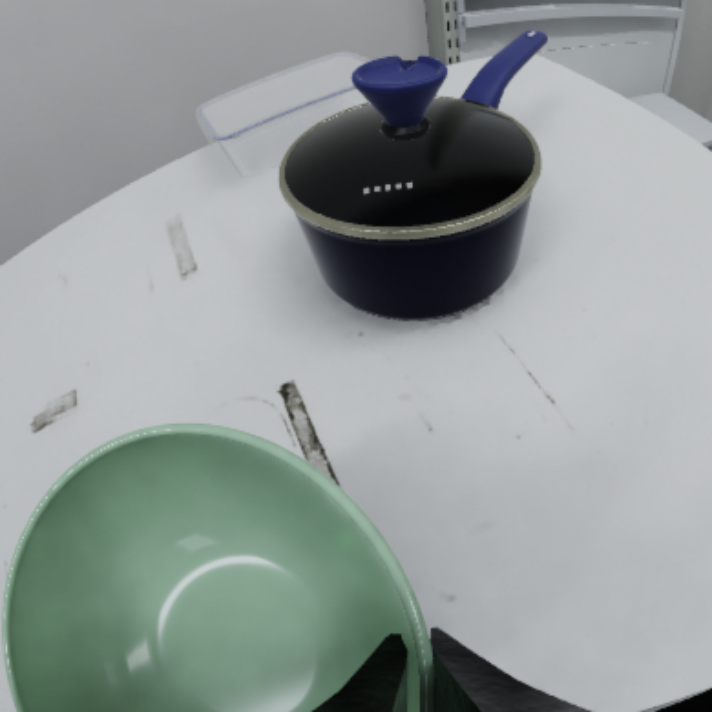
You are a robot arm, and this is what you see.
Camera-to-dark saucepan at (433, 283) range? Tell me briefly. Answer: The camera is 0.248 m from the dark saucepan at (433, 283).
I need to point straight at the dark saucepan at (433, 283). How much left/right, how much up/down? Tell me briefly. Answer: 0.021 m right and 0.130 m up, then it's aligned.
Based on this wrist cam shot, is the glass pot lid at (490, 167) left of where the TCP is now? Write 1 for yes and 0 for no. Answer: 0
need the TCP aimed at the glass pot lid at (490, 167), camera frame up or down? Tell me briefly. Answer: Camera frame says up.
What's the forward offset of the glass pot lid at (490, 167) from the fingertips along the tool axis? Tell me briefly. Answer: About 0.111 m.
